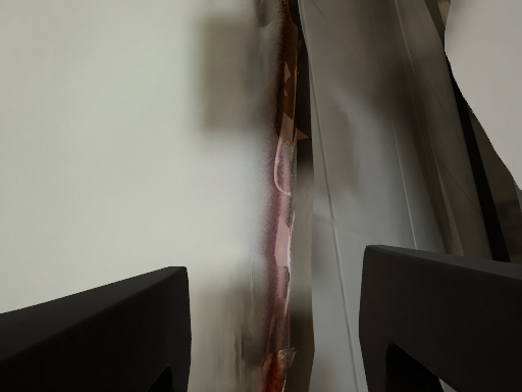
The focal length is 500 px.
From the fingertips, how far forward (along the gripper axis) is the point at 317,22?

Roughly 31.7 cm.

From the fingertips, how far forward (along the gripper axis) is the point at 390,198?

Roughly 34.6 cm.

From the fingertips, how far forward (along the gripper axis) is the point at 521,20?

Roughly 38.4 cm.

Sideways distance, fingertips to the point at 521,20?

Right by 21.9 cm.

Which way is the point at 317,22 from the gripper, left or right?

Right.

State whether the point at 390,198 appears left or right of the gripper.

Right.

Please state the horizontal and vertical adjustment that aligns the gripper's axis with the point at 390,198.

Right by 11.1 cm, down by 10.6 cm.

